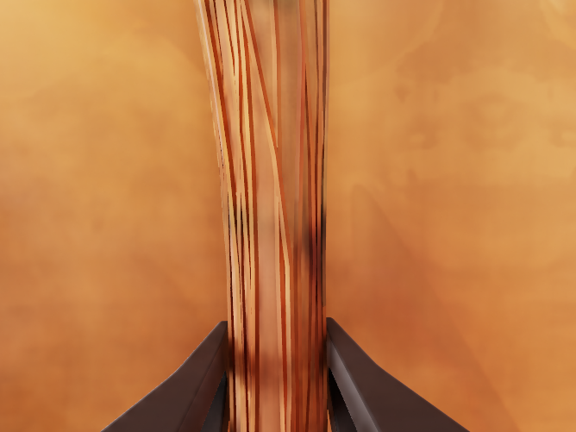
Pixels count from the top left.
How far back from the lens is the point at (26,409)? Measure in cm. 15.0
Give an estimate of the distance between the long brown utensil near (275,53) and the point at (200,112). Measure in cm. 7.2
How far do you reckon the point at (395,39) is from the point at (90,115)? Measure in cm. 13.0
